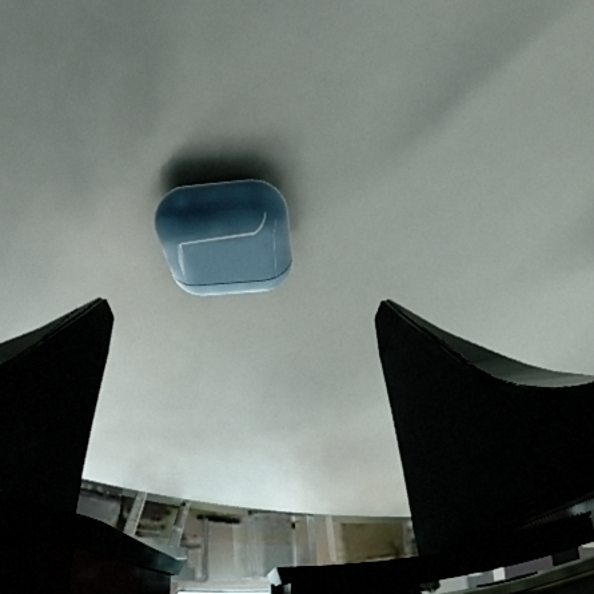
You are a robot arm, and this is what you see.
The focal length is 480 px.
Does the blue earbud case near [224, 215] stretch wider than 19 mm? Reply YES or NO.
YES
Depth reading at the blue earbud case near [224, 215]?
approximately 147 mm
